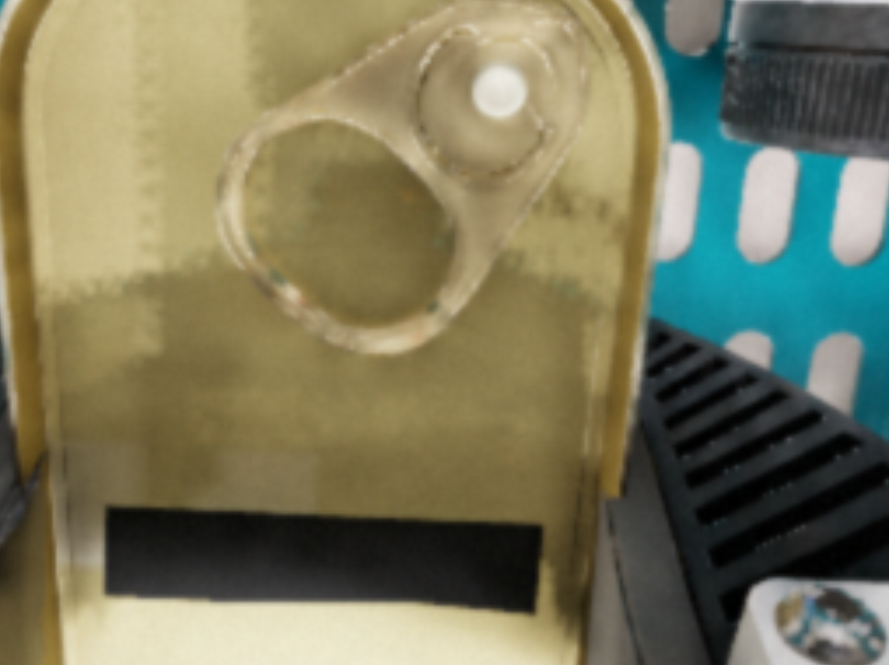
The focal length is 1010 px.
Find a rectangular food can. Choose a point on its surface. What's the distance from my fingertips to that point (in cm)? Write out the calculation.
Where the fingertips would meet: pixel (345, 372), depth ~ 13.0 cm
Rectangular food can: pixel (253, 582), depth ~ 9.8 cm
Forward = object depth - fingertip depth = 9.8 - 13.0 = -3.2 cm
Right of the fingertips ~ -0.6 cm
Down from the fingertips ~ 2.0 cm
Straight-line distance = sqrt(forward**2 + right**2 + down**2) = sqrt((-3.2)**2 + (-0.6)**2 + 2.0**2) = 3.8 cm
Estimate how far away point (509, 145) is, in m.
0.08
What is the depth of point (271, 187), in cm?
8.6
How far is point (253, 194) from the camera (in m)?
0.09
